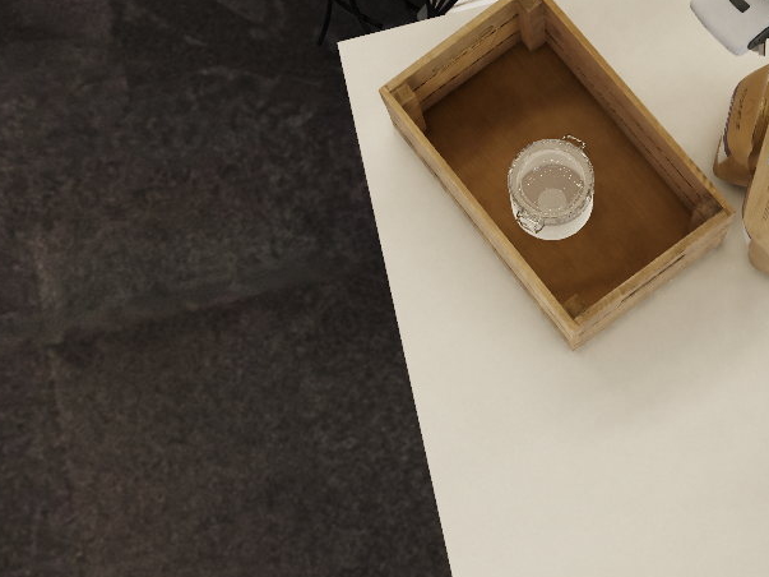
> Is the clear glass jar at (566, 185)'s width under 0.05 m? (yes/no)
No.
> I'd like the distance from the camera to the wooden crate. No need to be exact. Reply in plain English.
Depth: 1.8 m.
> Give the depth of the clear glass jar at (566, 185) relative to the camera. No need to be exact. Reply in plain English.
That's 1.6 m.
